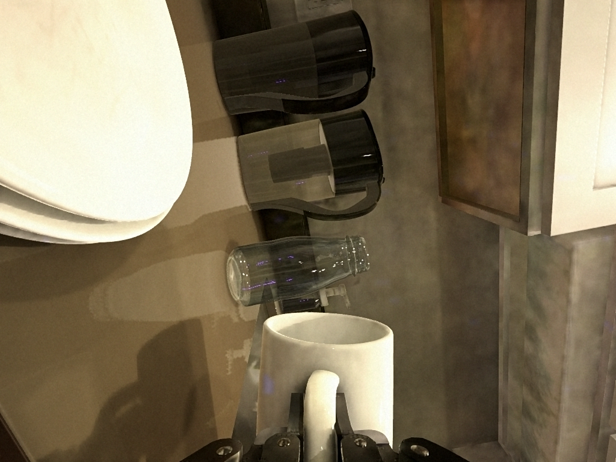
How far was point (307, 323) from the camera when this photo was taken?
0.221 metres

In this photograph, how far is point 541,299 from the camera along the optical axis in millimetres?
576

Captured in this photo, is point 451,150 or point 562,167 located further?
point 451,150

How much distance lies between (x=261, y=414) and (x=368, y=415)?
0.059 m

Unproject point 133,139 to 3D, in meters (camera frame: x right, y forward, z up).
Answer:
(-0.084, 0.140, 0.044)

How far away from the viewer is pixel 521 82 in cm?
42.7

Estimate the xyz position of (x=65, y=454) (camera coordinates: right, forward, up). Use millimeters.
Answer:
(-89, 106, -82)

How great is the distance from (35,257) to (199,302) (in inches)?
5.79

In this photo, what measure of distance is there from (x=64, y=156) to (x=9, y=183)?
3.1cm

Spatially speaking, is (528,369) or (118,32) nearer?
(118,32)

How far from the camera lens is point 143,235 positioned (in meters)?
0.183

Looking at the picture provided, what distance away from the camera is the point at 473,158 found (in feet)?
1.895

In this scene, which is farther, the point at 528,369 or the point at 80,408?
the point at 528,369

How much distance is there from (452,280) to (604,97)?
0.523 m

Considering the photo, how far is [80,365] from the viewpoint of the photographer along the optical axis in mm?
119

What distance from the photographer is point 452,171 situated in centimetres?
67.0

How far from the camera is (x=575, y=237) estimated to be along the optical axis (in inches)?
18.97
